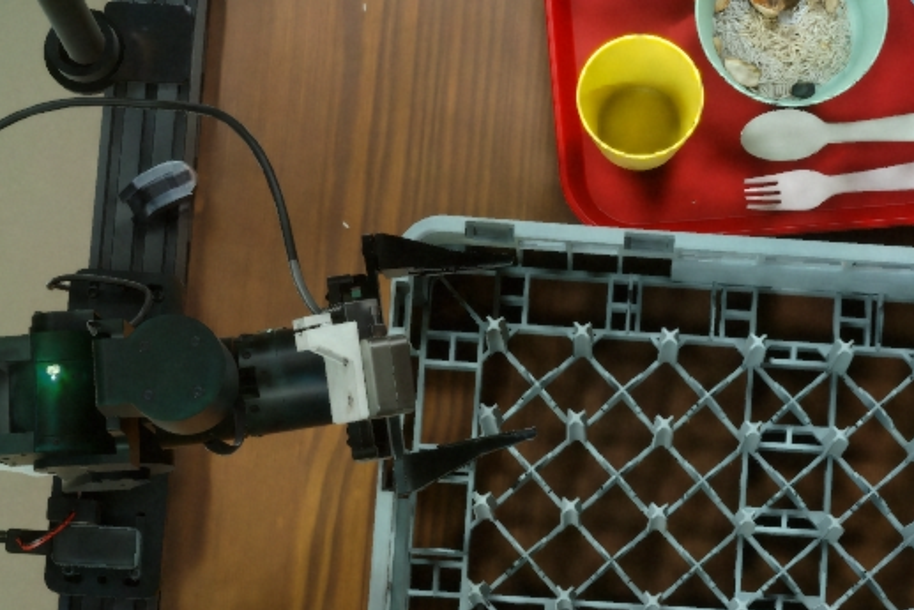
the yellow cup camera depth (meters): 1.8
